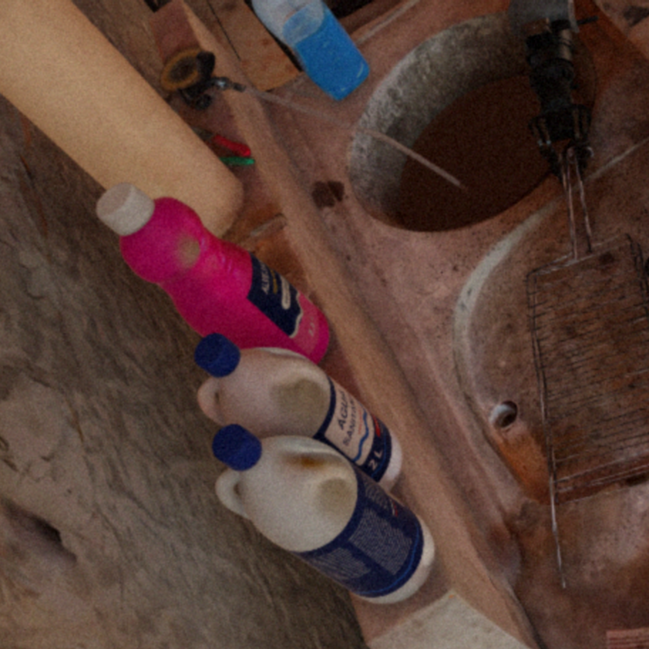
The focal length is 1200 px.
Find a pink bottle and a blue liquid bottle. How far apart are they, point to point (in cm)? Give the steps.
Pink bottle: pixel (235, 279), depth ≈ 129.6 cm
Blue liquid bottle: pixel (301, 19), depth ≈ 195.5 cm
Gap in the image plane ≈ 45.9 cm
Depth gap = 195.5 - 129.6 = 65.9 cm
Total distance = √(gap in the image plane² + depth gap²) = √(45.9² + 65.9²) = 80.3 cm
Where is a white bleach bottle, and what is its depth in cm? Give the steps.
Pixel: (376, 558)
Edges: (299, 559), (364, 474)
Size in the image = √((364 - 299)² + (559 - 474)²) = 107 px
Actual size ≈ 9.9 cm
Depth = focal length · actual size / size in the image = 1200 · 9.9 / 107 = 111.0 cm
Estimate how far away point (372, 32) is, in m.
2.13
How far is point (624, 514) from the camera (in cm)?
145.6
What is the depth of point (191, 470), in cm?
227.3
